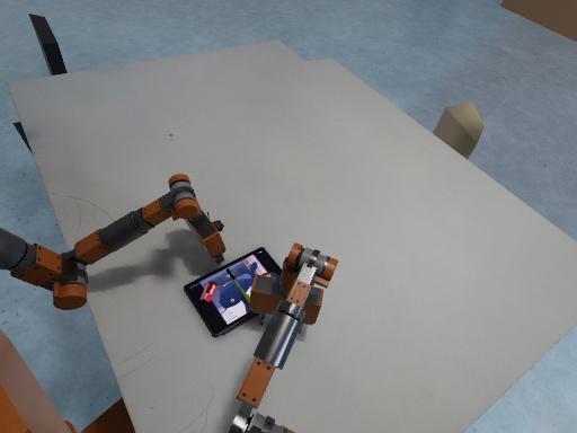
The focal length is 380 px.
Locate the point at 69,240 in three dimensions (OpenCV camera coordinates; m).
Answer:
(-0.611, 0.068, 1.072)

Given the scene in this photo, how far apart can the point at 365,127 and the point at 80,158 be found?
3.572ft

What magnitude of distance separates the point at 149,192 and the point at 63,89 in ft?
2.290

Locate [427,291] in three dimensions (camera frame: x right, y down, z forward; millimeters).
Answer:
(400, 215, 1106)

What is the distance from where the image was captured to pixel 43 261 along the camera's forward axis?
29.73 inches

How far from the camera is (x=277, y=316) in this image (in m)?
0.681

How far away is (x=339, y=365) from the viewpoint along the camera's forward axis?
0.931m

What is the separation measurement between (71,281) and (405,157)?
1215 millimetres

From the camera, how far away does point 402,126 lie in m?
1.660

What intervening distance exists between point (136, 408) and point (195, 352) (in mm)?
163

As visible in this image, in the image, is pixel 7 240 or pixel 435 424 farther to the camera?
pixel 435 424

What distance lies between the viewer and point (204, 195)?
1.249 metres

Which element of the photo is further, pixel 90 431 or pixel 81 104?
pixel 81 104

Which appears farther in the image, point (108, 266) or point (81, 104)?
point (81, 104)

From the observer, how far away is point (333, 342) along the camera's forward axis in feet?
3.178

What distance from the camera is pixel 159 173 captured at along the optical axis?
50.88 inches

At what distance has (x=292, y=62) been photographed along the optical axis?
1925mm
